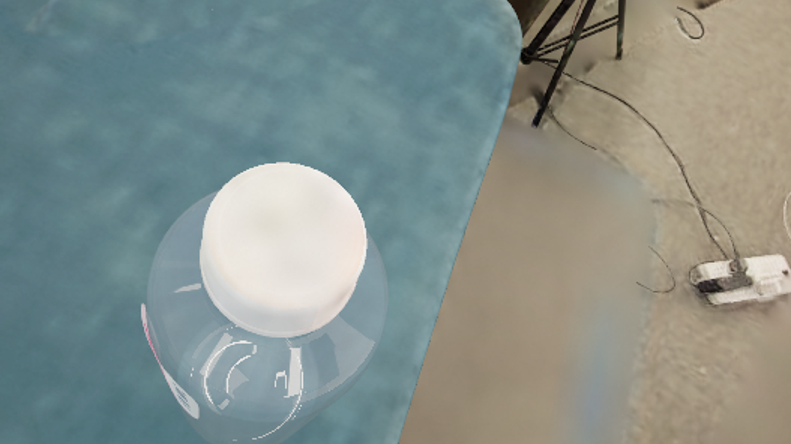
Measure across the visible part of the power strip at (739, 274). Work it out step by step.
Physical size ≈ 8.9 cm
Edge pixels: (738, 259), (743, 299)
Size in the image = √((743 − 738)² + (299 − 259)²) = 40 px
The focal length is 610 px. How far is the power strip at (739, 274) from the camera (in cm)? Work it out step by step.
Distance = focal length × physical size / size in the image = 610 × 8.9 / 40 = 135.7 cm
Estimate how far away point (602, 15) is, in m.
1.580
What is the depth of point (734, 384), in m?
1.256
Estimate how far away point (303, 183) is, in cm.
11.6
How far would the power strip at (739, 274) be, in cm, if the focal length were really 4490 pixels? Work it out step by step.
Distance = focal length × physical size / size in the image = 4490 × 8.9 / 40 = 999.0 cm
